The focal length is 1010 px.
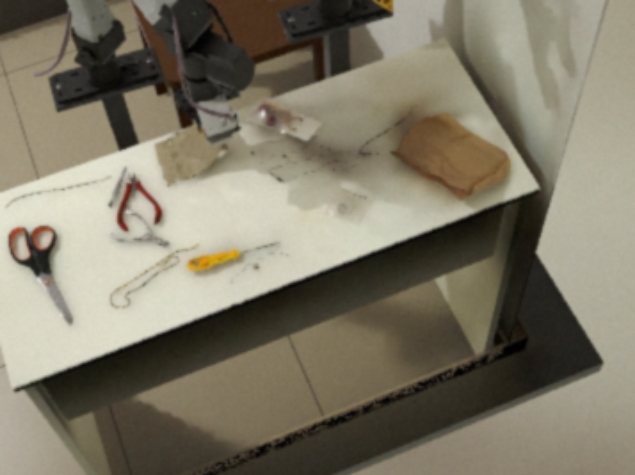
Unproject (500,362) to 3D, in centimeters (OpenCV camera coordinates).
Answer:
(42.6, 28.9, 239.2)

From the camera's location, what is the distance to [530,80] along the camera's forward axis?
170.7 cm

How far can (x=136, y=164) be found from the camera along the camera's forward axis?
1813 millimetres

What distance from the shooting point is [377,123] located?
183.8 centimetres

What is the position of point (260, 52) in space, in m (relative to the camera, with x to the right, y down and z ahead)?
(-0.130, -0.423, 2.300)

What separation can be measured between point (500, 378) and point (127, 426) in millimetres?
869

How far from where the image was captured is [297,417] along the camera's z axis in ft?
7.68

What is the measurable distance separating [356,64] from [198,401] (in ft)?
3.24

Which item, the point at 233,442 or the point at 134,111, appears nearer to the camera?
the point at 233,442

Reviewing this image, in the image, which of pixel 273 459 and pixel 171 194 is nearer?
pixel 171 194

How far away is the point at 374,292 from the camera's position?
1.94 metres

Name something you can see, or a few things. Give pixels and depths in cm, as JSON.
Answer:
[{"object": "beige fabric pouch", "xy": [171, 153], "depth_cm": 181.8}, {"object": "brown paper bag", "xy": [443, 139], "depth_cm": 177.2}, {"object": "clear bag", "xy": [353, 209], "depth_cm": 173.6}]

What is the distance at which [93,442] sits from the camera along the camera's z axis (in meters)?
2.16

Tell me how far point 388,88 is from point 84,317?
0.69m

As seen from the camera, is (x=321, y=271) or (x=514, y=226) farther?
(x=514, y=226)

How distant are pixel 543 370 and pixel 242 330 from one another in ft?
2.79

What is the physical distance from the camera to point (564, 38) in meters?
1.54

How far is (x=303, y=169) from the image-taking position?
1.79 meters
